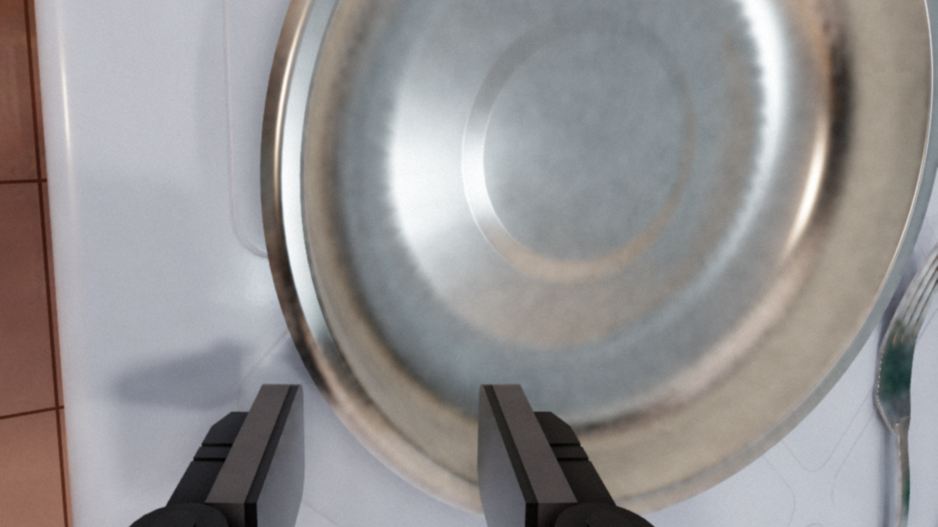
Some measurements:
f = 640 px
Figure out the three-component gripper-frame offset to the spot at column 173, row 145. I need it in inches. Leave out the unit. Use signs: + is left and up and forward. (+1.7, +2.0, +0.9)
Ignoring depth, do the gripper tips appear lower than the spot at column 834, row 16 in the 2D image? yes
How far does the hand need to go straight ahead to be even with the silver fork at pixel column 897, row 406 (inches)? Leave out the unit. 4.9
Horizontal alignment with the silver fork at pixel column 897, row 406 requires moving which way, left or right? right
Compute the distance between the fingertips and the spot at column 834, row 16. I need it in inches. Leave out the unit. 6.1
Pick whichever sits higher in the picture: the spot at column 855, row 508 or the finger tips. the finger tips
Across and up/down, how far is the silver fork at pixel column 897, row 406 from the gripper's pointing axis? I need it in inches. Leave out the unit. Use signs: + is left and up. (-7.5, -2.2)
